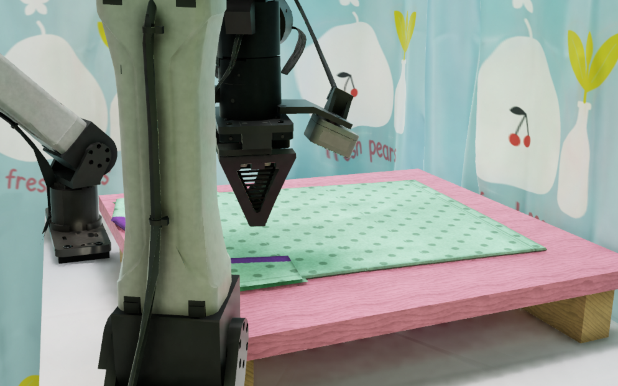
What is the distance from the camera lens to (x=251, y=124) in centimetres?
63.7

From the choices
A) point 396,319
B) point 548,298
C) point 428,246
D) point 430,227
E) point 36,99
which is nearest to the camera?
point 396,319

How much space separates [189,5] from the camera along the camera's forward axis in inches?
15.05

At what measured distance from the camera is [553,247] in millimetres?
796

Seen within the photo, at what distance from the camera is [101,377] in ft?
2.25

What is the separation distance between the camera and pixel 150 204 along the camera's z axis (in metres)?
0.42

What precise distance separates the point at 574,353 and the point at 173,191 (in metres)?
0.50

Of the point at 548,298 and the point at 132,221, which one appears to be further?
the point at 548,298

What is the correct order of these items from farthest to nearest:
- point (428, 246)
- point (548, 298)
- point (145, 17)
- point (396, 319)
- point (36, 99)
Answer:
1. point (36, 99)
2. point (428, 246)
3. point (548, 298)
4. point (396, 319)
5. point (145, 17)

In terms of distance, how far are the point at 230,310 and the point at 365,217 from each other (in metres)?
0.42

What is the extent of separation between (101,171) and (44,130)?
9.2 cm

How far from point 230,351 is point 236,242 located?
32.0 centimetres

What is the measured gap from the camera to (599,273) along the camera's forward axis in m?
0.72

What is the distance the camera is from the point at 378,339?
0.77 meters

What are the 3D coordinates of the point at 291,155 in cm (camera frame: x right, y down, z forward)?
(-1.5, -3.3, 64.9)

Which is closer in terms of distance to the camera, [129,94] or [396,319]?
[129,94]

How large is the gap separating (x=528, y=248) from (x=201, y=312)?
1.474ft

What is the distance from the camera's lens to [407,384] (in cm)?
68.0

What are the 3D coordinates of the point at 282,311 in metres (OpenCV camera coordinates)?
(-0.022, 0.100, 0.625)

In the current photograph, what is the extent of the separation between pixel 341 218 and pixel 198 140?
1.533 ft

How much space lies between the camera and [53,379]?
68.1cm

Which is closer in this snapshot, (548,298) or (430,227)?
(548,298)

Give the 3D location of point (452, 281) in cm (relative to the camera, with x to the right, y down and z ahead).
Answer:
(13.8, 8.4, 69.6)
